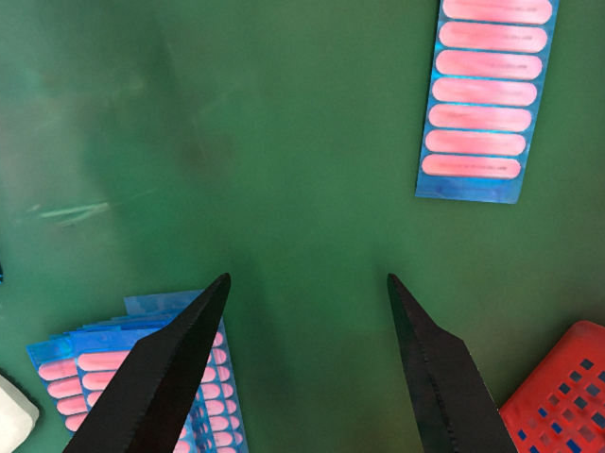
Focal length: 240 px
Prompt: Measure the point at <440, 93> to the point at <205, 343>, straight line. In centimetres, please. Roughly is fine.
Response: roughly 15 cm

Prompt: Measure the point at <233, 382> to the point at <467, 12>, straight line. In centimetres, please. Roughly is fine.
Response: roughly 23 cm

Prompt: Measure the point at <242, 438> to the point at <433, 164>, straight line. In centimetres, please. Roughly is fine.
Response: roughly 20 cm

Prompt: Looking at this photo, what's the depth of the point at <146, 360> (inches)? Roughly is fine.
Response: Somewhere near 3 in.

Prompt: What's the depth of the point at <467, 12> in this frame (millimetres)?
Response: 103 mm or so.

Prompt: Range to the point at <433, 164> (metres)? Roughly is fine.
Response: Roughly 0.12 m from the viewpoint.

